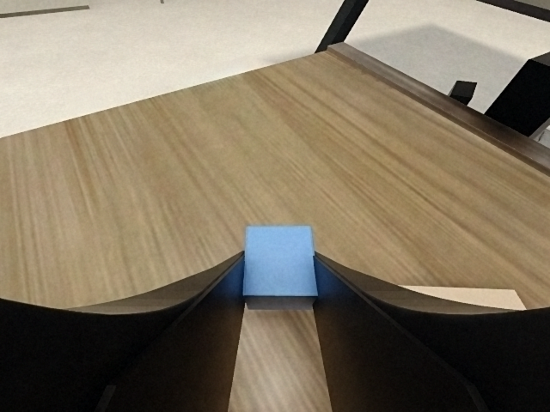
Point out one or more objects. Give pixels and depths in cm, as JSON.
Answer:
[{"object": "blue cube", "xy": [284, 271], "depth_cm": 9.6}]

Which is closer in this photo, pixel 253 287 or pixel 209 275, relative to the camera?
pixel 209 275

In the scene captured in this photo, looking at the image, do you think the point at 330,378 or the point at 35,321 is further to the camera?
the point at 330,378

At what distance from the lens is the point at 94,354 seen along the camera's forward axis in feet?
0.073

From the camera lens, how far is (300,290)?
0.301 feet

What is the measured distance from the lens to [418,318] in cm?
3.2

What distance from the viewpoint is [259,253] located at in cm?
10.0

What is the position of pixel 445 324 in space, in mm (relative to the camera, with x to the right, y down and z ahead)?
(19, 13, 27)

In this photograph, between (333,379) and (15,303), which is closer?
(15,303)

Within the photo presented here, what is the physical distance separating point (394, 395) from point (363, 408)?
18 millimetres

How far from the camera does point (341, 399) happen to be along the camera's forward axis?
66mm

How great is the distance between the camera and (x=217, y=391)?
0.207 feet

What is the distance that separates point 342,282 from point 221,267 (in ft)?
0.119

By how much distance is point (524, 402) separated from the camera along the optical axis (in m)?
0.019

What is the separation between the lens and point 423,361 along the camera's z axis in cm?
3.0

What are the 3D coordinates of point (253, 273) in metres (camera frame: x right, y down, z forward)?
(-0.009, 0.027, 0.095)

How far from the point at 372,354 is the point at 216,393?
0.141 feet
